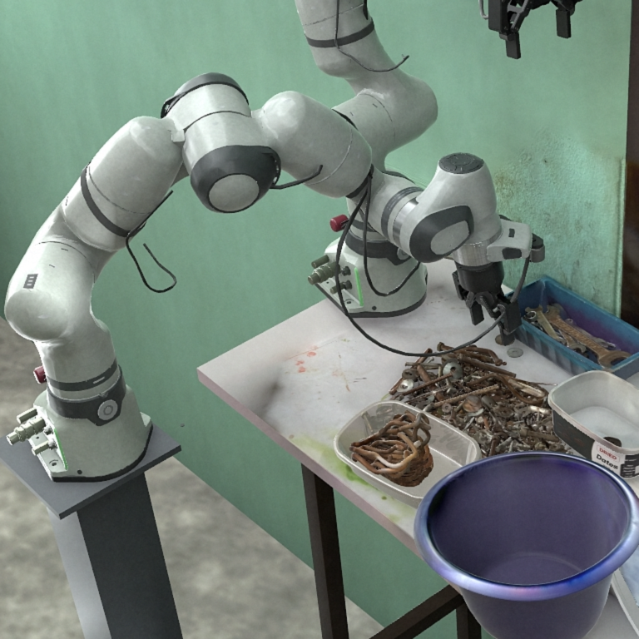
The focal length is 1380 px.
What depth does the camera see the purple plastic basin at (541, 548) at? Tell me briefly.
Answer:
1.94 m.
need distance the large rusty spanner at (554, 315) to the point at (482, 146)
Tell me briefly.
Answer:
Straight line: 0.32 m.
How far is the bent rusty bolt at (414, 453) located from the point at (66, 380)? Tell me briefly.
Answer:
0.53 m or so.
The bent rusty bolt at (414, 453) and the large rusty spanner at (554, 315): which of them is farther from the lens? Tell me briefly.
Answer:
The large rusty spanner is the farther one.
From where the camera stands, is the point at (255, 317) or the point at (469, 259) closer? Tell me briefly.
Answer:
It's the point at (469, 259).
